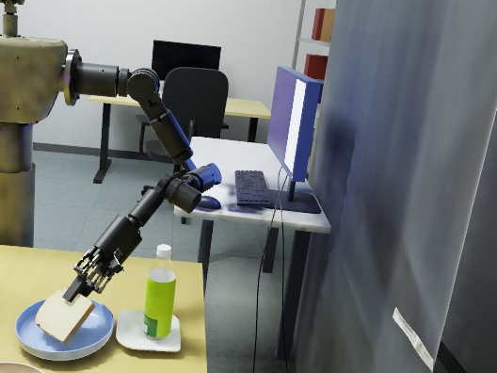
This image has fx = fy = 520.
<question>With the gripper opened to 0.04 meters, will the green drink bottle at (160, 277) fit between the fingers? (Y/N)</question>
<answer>N</answer>
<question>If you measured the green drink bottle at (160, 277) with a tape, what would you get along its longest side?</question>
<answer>0.191 meters</answer>
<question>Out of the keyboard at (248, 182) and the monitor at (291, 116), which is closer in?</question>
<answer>the monitor</answer>
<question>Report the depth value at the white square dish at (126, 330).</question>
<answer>1.156 meters</answer>
